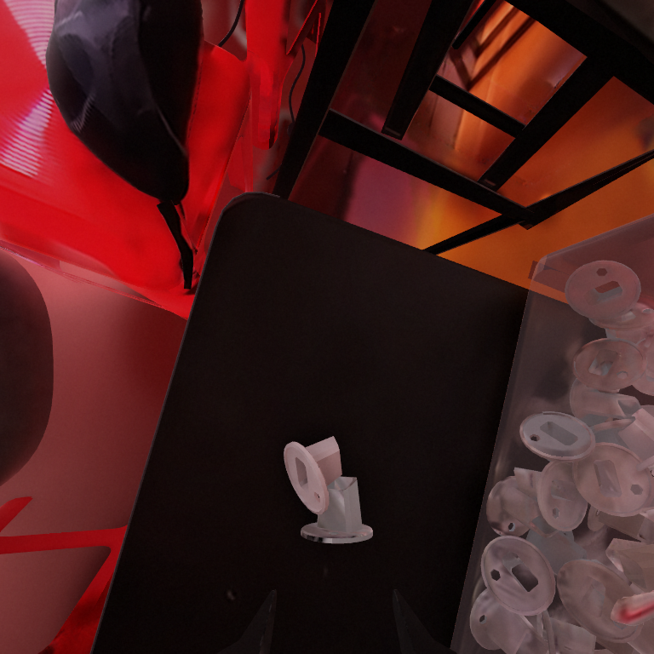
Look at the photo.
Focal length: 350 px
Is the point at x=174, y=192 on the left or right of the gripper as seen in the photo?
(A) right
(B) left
B
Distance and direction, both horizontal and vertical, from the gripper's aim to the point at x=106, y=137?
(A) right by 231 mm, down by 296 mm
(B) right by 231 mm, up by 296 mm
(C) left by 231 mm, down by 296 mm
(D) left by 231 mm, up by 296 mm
D
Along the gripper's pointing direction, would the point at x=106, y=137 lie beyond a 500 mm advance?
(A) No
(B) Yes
A
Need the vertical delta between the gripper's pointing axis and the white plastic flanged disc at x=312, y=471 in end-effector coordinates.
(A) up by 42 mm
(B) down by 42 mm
A
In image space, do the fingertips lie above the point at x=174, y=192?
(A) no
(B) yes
A
